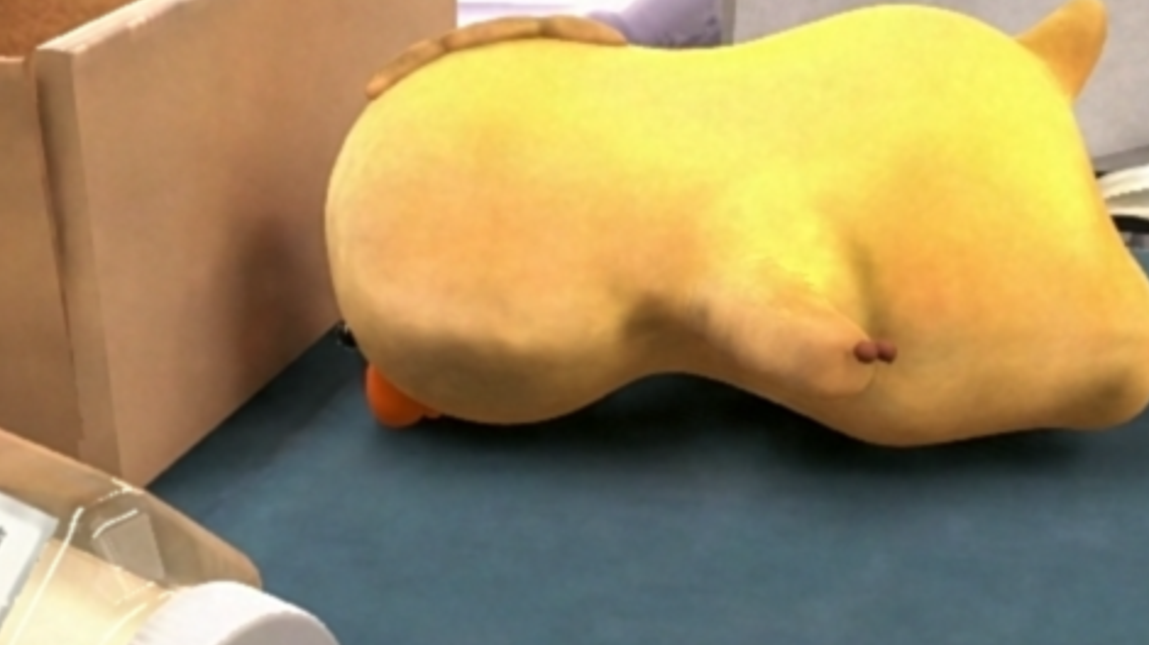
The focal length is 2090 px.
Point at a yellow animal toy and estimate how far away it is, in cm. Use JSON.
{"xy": [878, 147], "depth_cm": 48.3}
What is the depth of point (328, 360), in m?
0.605
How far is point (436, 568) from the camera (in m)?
0.483
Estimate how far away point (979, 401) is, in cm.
49.3
